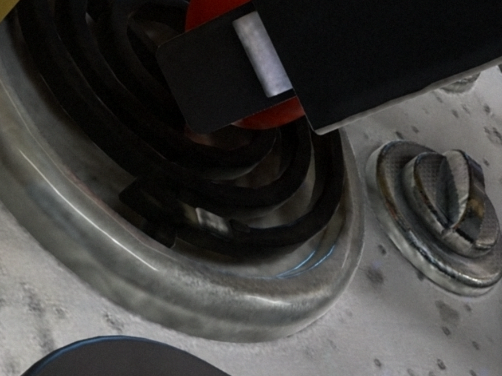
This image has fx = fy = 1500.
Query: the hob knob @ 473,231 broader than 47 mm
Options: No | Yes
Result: No
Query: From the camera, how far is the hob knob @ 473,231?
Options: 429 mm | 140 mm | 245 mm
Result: 429 mm
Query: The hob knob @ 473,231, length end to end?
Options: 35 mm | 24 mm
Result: 35 mm
